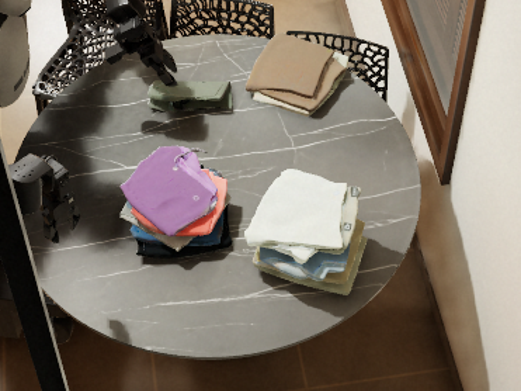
Q: Figure out whether the folded brown garment seen at (x=287, y=65) or the black lattice chair seen at (x=69, y=14) is nearer the camera.
A: the folded brown garment
Q: Give the depth of the green drawstring shorts seen at (x=193, y=92) relative to the camera. I need it in m.
A: 3.68 m
Q: Tell me how far into the scene the purple drawstring shorts seen at (x=173, y=173) sits, measured from the camera. I need it in m.
A: 3.37 m
Q: the folded white garment seen at (x=282, y=224) how wide
I need it in m.
A: 0.29 m
Q: Edge to edge, how wide is the folded brown garment seen at (x=287, y=65)? I need it in m.
A: 0.27 m
Q: How far does the folded white garment seen at (x=282, y=224) lie from the point of view of this shot? I need it in m.
A: 3.23 m
